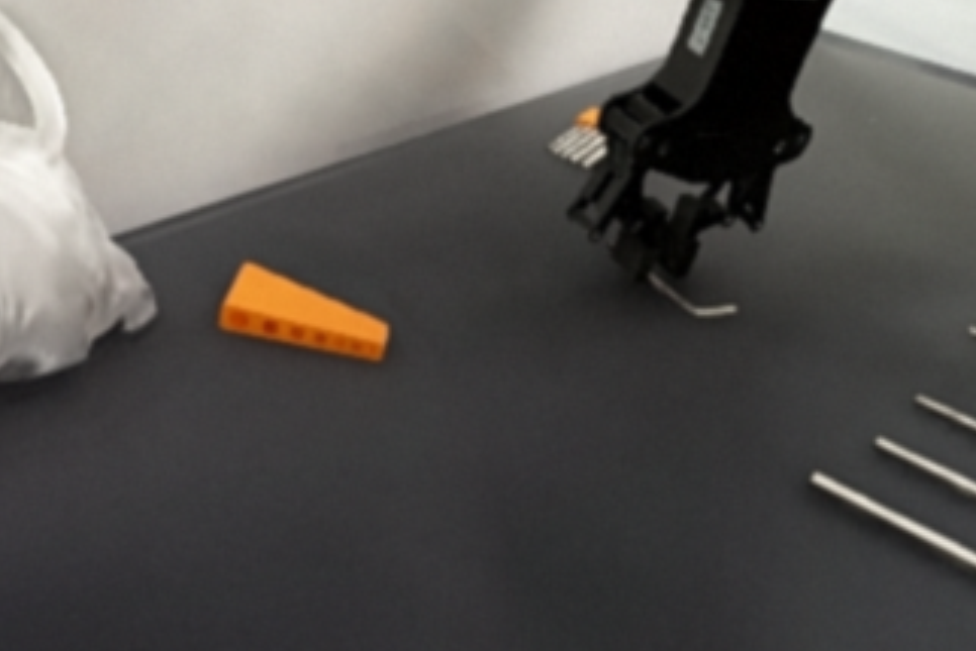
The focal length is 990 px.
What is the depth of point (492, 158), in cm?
53.0
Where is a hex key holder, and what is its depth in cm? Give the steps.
Pixel: (280, 313)
Edges: (227, 294), (387, 327)
Span in the image = √((387 − 227)² + (327 − 294)²) = 163 px
True span ≈ 5.7 cm
Distance = focal length × true span / span in the image = 990 × 5.7 / 163 = 34.6 cm
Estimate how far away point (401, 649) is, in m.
0.238
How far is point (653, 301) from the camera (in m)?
0.419
